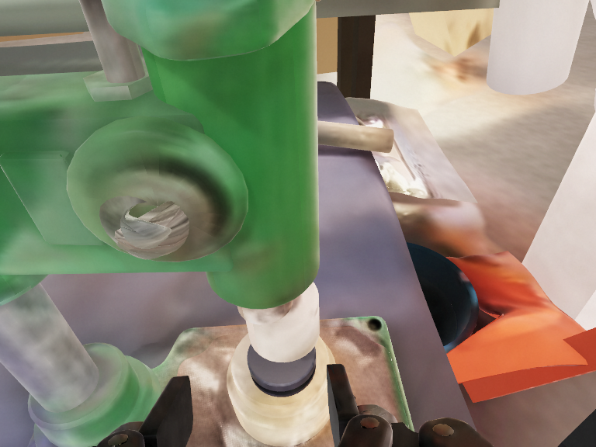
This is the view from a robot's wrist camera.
<question>Tell me the distance from the camera to pixel x=296, y=76. [centimeters] Roughly is fine. Digits only.</question>
<answer>10</answer>
<question>Is the distance from the camera to pixel x=433, y=305 smaller than the distance from the camera to pixel x=68, y=332? Write 1 for yes and 0 for no.</question>
<answer>0</answer>
<question>Give the depth of pixel x=308, y=13 relative to the camera. [centimeters] Roughly is fine. Digits only.</question>
<answer>9</answer>
<question>How far back from the lens is pixel x=594, y=144 in centimeters? Roughly is fine. Digits only.</question>
<answer>65</answer>
<question>Need depth of pixel x=387, y=150 from the camera. [centimeters] Roughly is fine. Digits only.</question>
<answer>45</answer>
<question>If I'm looking through this camera, how far away is pixel x=387, y=406 in centimeters? Roughly is fine. Digits only.</question>
<answer>22</answer>
<question>distance from pixel x=387, y=406 to pixel x=308, y=13 in centimeters? Roughly is fine. Digits only.</question>
<answer>20</answer>
<question>distance pixel x=433, y=305 and pixel x=594, y=144
[centimeters] Roughly is fine. Digits only.</question>
<answer>38</answer>
